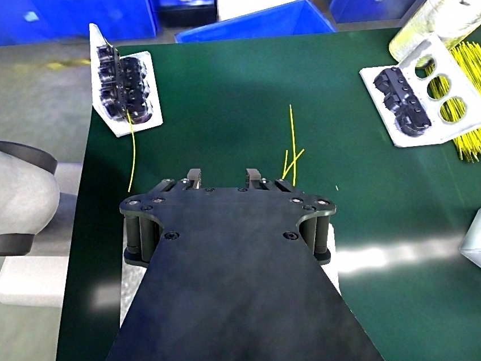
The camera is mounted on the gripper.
The socket assembly at (406, 121) is positioned to the gripper's right.
Projected onto the approach axis, the distance from the fingertips to the socket assembly at (406, 121) comes to 239 mm.
The end effector points straight at pixel (420, 126) after shifting 343 mm right and 26 mm up.
Looking down the gripper's axis, the fingertips are behind pixel (225, 153) by 227 mm.
Relative to the end effector, pixel (3, 177) falls on the left.
The horizontal offset in the image from the tool tip to pixel (225, 153) is 10 mm right.
